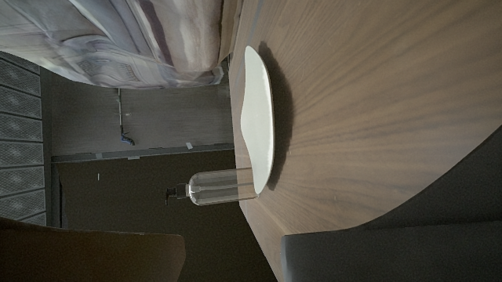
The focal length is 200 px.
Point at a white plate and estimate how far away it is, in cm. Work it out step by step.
Position in the image: (263, 122)
Edges: (257, 52), (257, 194)
Size in the image = 194 - 52 = 142 px
Physical size: about 22.9 cm
Distance from the camera = focal length * physical size / size in the image = 200 * 22.9 / 142 = 32.3 cm
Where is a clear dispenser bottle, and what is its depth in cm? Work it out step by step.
Position in the image: (217, 181)
Edges: (220, 170), (224, 202)
Size in the image = sqrt((224 - 220)^2 + (202 - 170)^2) = 32 px
Physical size: about 6.6 cm
Distance from the camera = focal length * physical size / size in the image = 200 * 6.6 / 32 = 41.2 cm
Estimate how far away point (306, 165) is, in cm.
20.9
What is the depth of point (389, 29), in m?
0.103
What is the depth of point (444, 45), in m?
0.080
